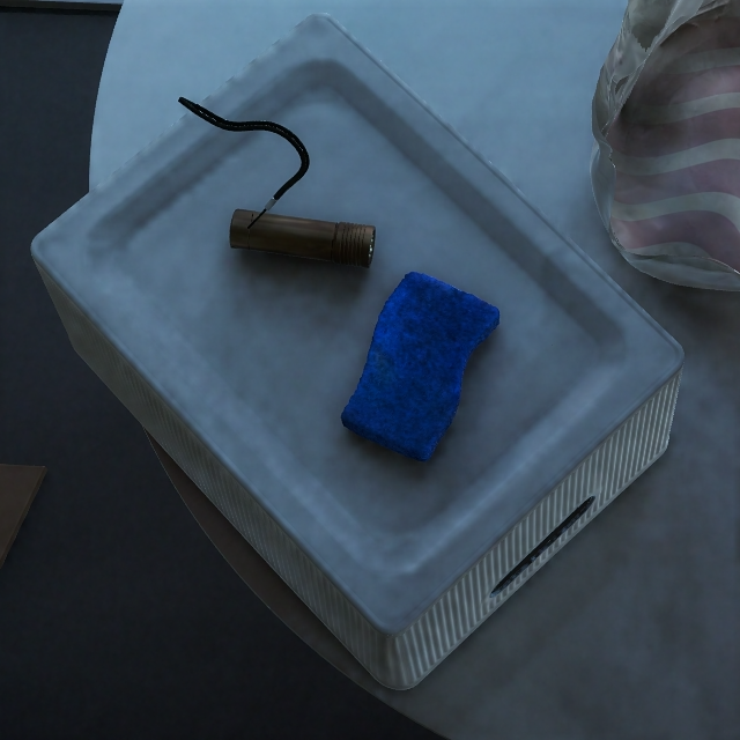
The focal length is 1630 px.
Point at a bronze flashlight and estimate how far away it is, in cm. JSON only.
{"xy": [331, 238], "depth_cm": 103.6}
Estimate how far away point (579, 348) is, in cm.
103.4
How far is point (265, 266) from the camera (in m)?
1.059
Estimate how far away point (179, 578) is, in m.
1.900
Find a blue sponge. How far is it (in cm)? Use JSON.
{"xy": [405, 364], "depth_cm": 101.3}
